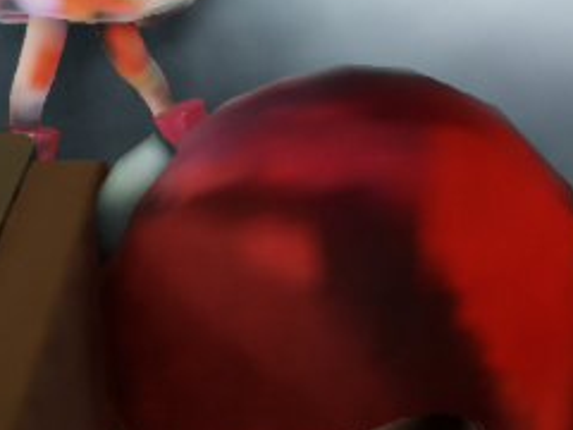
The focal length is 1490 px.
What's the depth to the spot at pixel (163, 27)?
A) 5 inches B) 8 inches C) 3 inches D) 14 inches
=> A) 5 inches
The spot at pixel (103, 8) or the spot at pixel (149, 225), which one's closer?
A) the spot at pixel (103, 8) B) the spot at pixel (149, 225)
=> B) the spot at pixel (149, 225)
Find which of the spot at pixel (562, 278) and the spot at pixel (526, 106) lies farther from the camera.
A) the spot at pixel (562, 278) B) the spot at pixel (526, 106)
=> B) the spot at pixel (526, 106)
